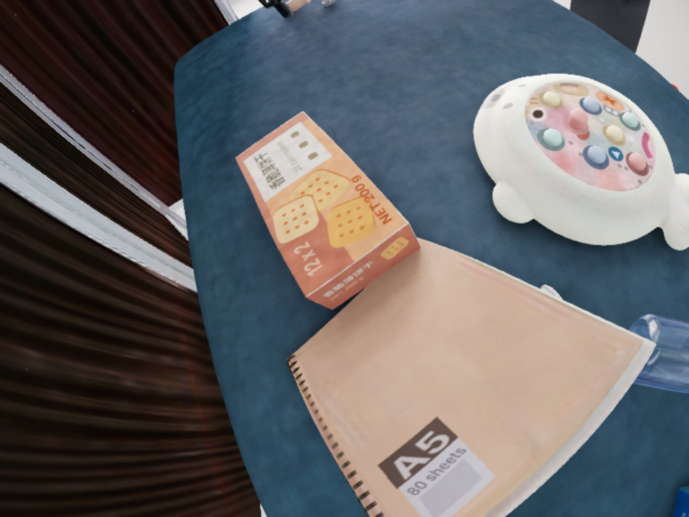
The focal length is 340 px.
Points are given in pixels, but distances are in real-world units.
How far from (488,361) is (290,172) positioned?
230 mm

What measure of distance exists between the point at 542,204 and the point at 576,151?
62mm

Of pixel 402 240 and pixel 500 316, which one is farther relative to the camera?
pixel 402 240

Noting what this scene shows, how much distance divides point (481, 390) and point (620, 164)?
0.230 meters

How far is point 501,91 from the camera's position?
0.300 m

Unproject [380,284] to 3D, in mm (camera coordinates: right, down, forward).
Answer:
(30, 21, 275)

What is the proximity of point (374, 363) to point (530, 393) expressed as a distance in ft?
0.354

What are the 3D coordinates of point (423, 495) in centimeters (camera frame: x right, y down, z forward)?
(4.2, 12.4, 14.2)

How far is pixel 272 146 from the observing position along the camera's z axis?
331 millimetres

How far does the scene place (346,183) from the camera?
0.271m

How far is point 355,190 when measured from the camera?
0.264 meters

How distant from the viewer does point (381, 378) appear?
0.212 metres

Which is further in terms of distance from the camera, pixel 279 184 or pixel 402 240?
pixel 279 184

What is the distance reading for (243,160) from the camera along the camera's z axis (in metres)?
0.337

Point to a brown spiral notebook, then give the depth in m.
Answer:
(510, 383), 0.159 m

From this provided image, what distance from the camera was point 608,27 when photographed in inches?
17.53

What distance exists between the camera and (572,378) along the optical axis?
0.453 ft

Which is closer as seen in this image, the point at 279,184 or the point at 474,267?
the point at 474,267
